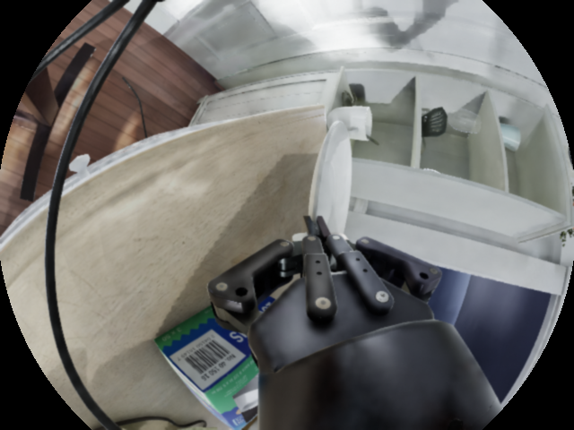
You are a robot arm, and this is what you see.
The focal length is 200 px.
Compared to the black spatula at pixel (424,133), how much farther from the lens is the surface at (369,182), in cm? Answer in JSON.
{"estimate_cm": 13.4}
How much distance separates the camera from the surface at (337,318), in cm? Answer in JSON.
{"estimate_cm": 7.0}
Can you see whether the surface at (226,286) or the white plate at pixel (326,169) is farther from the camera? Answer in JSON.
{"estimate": "white plate at pixel (326,169)"}
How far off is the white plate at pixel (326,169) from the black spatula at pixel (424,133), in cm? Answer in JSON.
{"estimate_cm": 38.4}
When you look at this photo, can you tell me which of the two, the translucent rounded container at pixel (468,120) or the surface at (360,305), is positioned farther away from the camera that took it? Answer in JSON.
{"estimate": "translucent rounded container at pixel (468,120)"}
